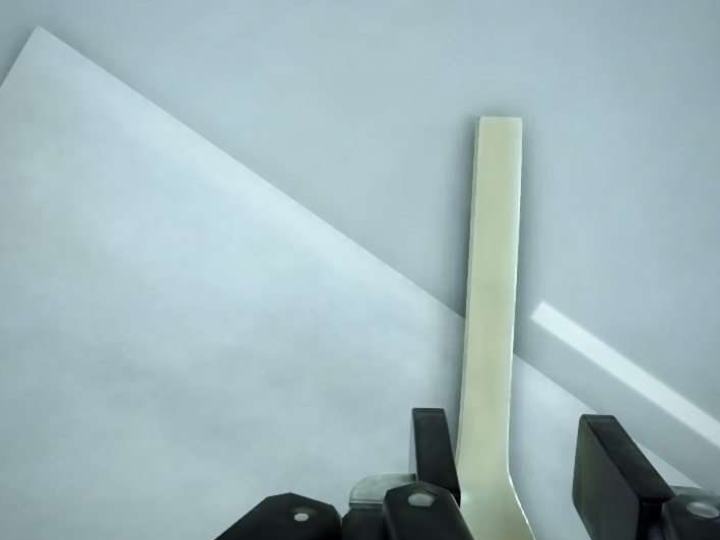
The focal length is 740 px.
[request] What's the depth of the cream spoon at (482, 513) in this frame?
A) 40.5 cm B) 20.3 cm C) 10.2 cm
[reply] B)
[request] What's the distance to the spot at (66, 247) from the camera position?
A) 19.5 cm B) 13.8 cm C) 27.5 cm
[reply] A)
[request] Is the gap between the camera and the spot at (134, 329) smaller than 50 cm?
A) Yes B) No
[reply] A)
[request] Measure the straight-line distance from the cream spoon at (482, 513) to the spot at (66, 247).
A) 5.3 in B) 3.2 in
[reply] A)
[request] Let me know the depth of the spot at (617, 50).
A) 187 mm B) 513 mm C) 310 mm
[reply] A)
